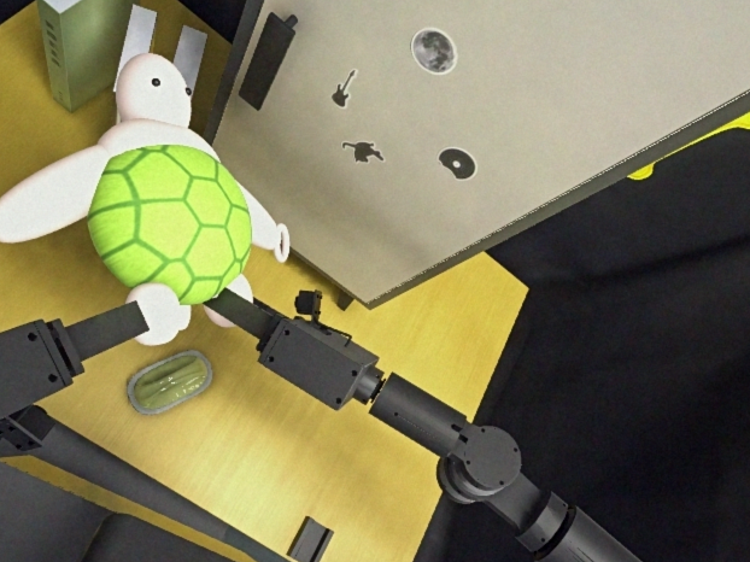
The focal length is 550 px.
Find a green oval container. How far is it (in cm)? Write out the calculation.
Position in the image: (164, 392)
Edges: (159, 362), (179, 402)
Size in the image = √((179 - 159)² + (402 - 362)²) = 45 px
Real size ≈ 7.8 cm
Distance = focal length × real size / size in the image = 550 × 7.8 / 45 = 95.3 cm
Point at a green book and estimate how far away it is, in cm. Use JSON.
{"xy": [70, 12], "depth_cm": 79.1}
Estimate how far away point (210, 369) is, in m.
0.975
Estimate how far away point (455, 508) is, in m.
1.877
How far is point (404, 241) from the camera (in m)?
0.792
